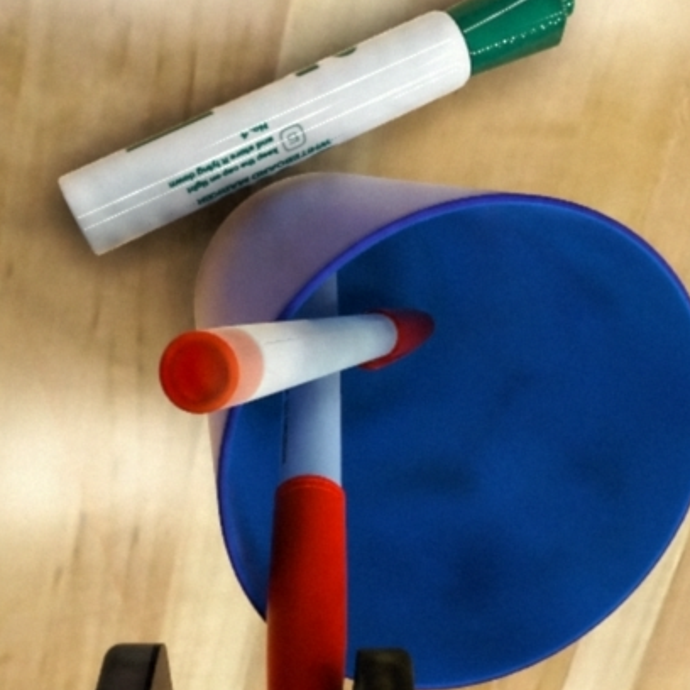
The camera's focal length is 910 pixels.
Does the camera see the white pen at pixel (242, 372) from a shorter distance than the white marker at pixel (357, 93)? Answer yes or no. yes
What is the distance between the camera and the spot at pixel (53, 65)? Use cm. 19.3cm
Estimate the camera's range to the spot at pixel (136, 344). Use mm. 216mm
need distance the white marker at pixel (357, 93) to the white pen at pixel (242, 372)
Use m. 0.123m
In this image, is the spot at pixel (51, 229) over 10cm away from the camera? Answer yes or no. yes
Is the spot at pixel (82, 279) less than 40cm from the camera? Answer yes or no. yes
